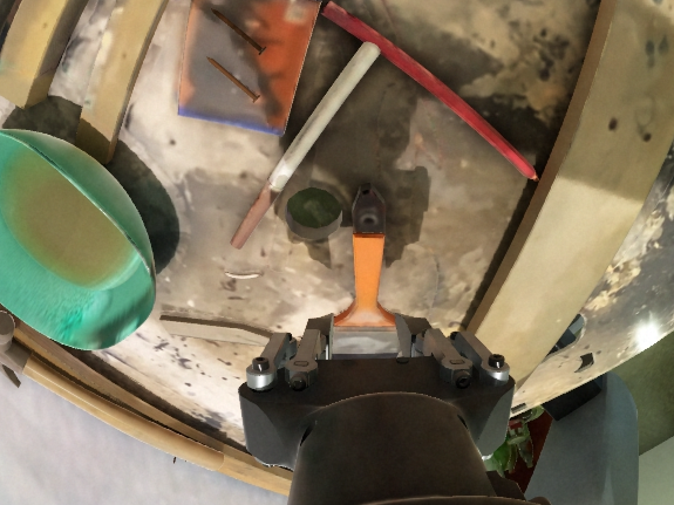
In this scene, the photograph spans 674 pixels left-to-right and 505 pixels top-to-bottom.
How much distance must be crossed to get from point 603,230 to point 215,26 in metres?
0.27

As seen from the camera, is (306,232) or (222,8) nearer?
(222,8)

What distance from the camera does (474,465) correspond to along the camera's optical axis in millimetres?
64

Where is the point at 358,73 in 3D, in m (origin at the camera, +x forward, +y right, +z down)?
(0.178, 0.011, -0.091)

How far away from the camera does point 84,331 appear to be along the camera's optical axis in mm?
254

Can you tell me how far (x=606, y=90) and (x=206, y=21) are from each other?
21.5 cm

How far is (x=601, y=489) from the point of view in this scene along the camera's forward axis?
0.36 metres

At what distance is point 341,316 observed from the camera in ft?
0.96

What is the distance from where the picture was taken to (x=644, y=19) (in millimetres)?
129

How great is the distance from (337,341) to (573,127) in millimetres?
231

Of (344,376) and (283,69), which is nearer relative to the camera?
(344,376)

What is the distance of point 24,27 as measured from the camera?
0.13 metres

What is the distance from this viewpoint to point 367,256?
0.823ft

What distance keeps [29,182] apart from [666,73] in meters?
0.42

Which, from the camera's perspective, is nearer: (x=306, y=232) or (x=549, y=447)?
(x=306, y=232)

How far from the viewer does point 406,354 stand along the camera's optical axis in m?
0.18

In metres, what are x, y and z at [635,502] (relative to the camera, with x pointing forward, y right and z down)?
(0.371, 0.474, 0.391)
